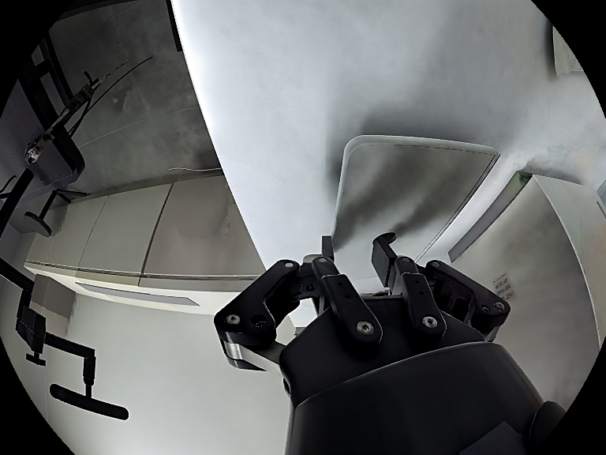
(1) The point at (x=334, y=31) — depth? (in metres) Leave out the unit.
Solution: 0.069
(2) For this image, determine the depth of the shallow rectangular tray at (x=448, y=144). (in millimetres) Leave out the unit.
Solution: 88
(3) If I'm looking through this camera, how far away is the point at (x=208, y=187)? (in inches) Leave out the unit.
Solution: 41.8
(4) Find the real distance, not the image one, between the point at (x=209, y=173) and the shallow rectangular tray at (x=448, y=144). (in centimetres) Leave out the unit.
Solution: 127.2
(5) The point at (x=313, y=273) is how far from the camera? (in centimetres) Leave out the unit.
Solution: 11.6
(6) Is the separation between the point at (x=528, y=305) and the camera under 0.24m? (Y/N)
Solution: Y
